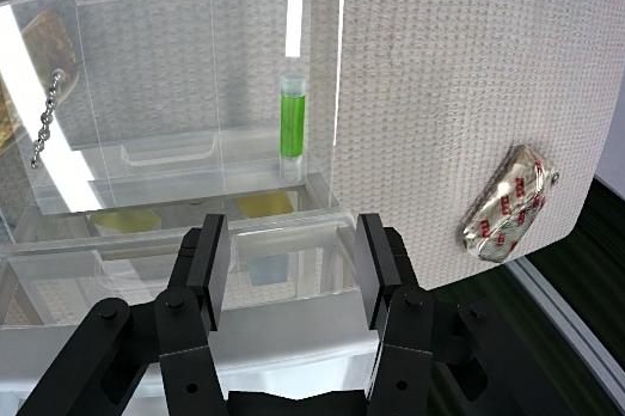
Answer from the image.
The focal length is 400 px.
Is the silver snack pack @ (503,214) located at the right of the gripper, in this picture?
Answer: yep
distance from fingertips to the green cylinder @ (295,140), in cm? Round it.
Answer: I'd put it at 11 cm.
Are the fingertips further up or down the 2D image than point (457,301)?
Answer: In the 2D image, the fingertips appear further up.
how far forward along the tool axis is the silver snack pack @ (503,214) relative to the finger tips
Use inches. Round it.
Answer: 9 in or so.
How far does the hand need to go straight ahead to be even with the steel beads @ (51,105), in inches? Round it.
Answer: About 3 in along the axis.
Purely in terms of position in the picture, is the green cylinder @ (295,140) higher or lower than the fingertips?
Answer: The green cylinder @ (295,140) is higher in the picture.
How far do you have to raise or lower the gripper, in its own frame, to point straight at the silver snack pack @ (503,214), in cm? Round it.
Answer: You'd move 17 cm down.
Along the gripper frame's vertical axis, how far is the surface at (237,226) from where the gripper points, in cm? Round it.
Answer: The gripper should go 4 cm down.
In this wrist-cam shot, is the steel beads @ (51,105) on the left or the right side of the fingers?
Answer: It's left for the steel beads @ (51,105).
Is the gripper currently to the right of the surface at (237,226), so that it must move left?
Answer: yep
